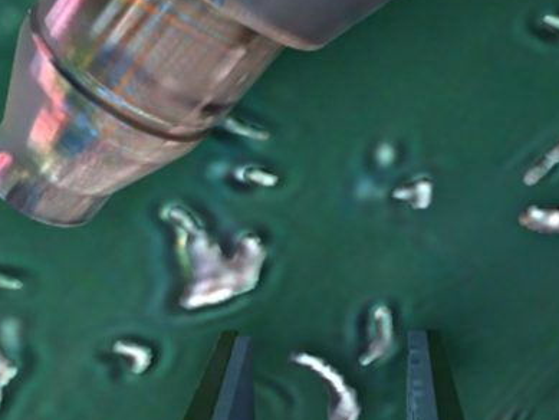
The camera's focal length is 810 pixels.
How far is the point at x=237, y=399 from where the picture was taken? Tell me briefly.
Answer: 165 mm.
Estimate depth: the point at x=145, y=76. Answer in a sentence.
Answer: It's 128 mm away.
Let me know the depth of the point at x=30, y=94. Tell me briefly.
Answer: Somewhere near 137 mm.
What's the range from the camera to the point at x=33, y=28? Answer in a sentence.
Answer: That's 135 mm.
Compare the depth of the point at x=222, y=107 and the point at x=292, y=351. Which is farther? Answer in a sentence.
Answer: The more distant is the point at x=292, y=351.
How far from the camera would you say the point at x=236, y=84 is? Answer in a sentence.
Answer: The camera is 135 mm from the point at x=236, y=84.
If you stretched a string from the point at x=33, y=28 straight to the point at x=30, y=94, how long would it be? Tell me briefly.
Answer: Straight line: 10 mm.
